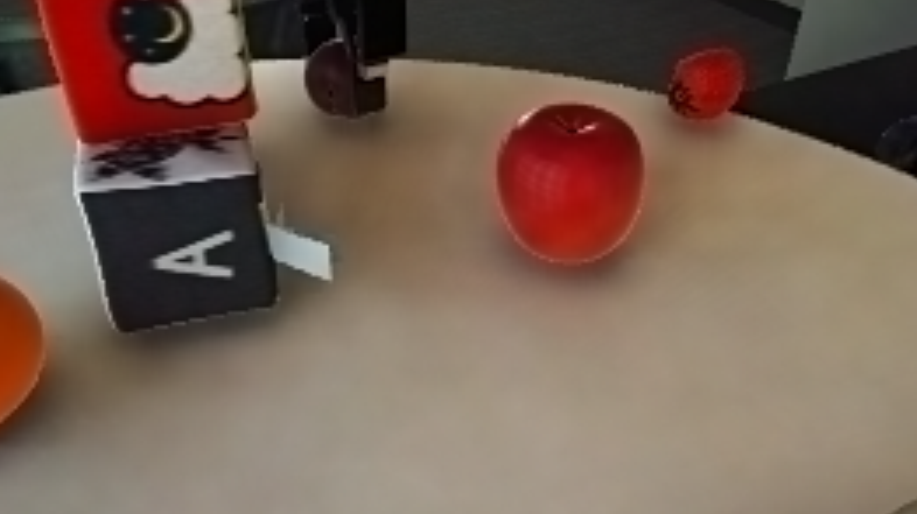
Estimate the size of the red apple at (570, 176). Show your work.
True size: about 7.9 cm
Edge pixels: (570, 105), (570, 261)
Size in the image = 261 - 105 = 156 px
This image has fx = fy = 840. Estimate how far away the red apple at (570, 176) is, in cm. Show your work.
Distance from the camera = focal length * true size / size in the image = 840 * 7.9 / 156 = 42.5 cm
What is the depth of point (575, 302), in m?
0.42
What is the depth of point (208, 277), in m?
0.38
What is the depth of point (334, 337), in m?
0.40
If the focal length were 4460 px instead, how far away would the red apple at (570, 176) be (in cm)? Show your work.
Distance from the camera = focal length * true size / size in the image = 4460 * 7.9 / 156 = 225.9 cm
